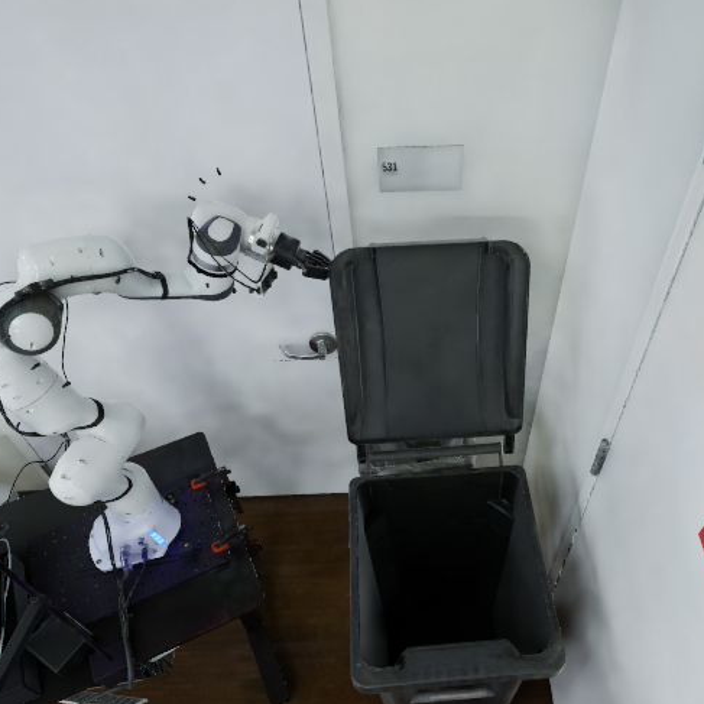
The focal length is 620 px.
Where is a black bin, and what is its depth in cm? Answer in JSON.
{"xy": [489, 619], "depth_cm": 226.9}
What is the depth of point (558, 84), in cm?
137.8
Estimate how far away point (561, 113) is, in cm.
142.8
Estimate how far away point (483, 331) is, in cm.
154.7
